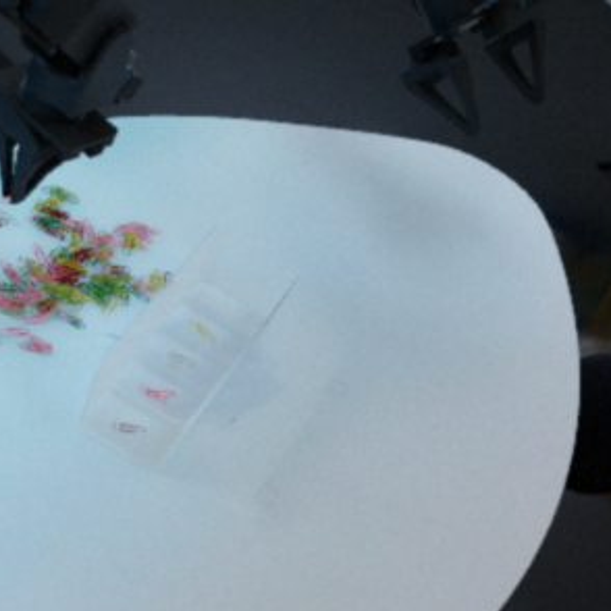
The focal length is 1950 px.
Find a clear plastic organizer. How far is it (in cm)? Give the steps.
Pixel: (254, 395)
Endpoints: (137, 315), (305, 423)
Span in pixels = √((305 − 137)² + (423 − 315)²) = 200 px
True span ≈ 17.4 cm
Distance = focal length × true span / span in pixels = 1950 × 17.4 / 200 = 169.7 cm
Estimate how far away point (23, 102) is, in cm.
156.2
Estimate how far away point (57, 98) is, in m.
1.53
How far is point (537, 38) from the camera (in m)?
1.85
